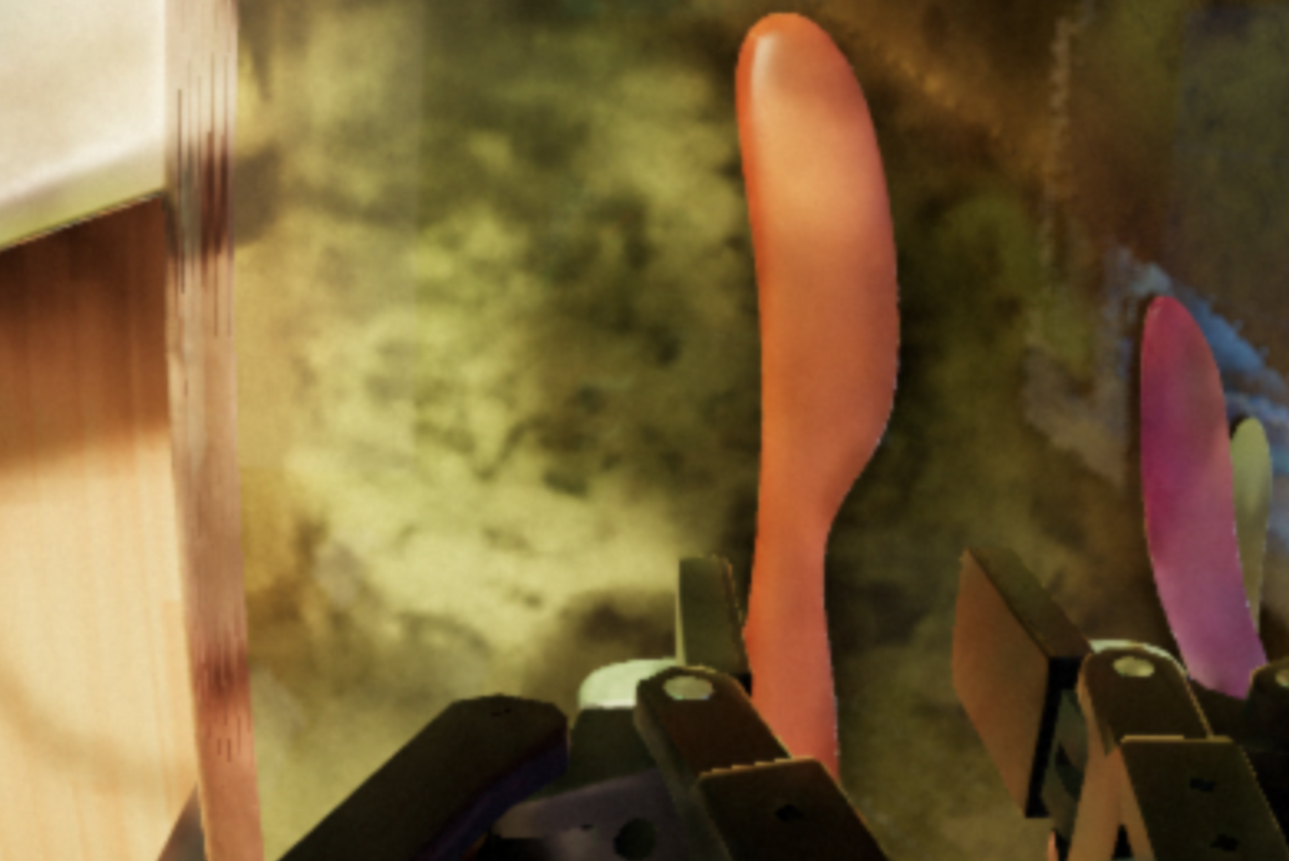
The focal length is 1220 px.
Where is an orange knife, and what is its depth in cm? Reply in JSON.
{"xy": [812, 222], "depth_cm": 18.6}
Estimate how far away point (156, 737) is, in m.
1.25
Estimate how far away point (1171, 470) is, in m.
0.20
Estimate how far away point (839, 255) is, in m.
0.19
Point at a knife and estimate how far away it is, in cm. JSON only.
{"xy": [1185, 440], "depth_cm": 19.7}
